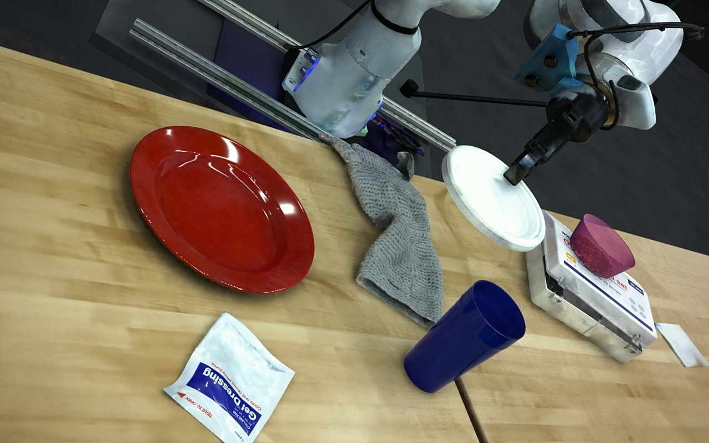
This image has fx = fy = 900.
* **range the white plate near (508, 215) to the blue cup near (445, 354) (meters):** 0.19
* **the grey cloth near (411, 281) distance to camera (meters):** 1.28
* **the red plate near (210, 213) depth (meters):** 1.11
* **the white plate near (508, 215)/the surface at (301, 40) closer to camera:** white plate near (508, 215)
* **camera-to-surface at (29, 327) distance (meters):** 0.85
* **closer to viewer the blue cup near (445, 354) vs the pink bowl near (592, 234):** blue cup
